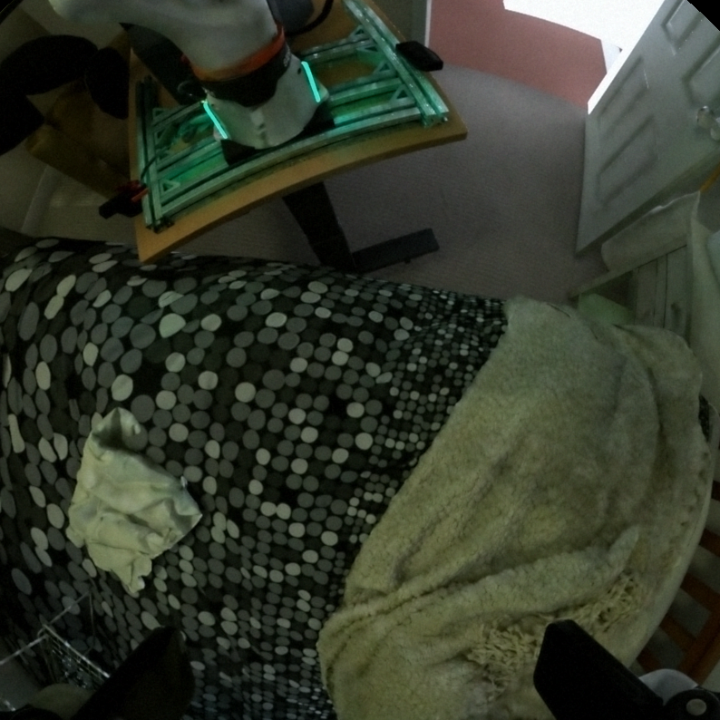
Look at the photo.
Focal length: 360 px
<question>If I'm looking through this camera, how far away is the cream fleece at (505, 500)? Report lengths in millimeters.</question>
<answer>395mm</answer>
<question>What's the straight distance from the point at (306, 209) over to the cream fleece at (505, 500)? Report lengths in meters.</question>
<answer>0.579m</answer>
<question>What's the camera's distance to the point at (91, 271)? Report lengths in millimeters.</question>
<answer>572mm</answer>
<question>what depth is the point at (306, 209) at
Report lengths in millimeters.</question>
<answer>624mm</answer>
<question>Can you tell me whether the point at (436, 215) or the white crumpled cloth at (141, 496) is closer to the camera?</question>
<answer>the white crumpled cloth at (141, 496)</answer>
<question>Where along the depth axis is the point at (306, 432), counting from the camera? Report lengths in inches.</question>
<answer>18.1in</answer>
